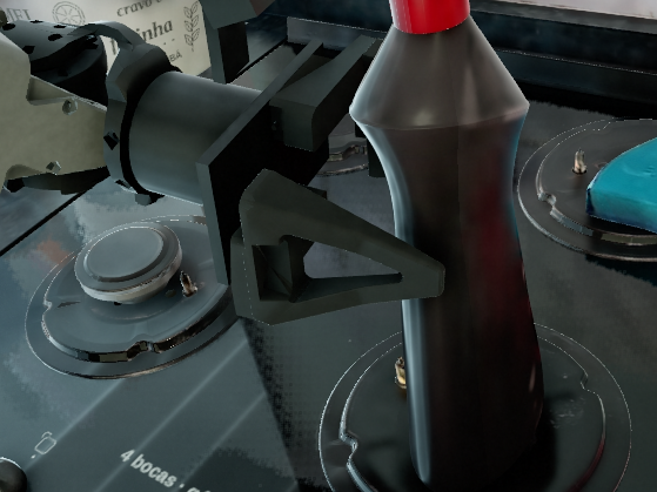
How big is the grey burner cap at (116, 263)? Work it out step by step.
Real span ≈ 6.9 cm
Opposite edges: (75, 263), (179, 263)
Apparent span = 179 − 75 = 104 px
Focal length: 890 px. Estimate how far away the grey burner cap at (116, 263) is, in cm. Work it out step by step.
Depth = focal length × real span ÷ apparent span = 890 × 6.9 ÷ 104 = 59.0 cm
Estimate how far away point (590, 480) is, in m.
0.424
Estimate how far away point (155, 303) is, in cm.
57.5
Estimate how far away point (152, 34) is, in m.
0.770
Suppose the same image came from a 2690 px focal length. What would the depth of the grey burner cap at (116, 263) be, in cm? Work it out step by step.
Depth = focal length × real span ÷ apparent span = 2690 × 6.9 ÷ 104 = 178.5 cm
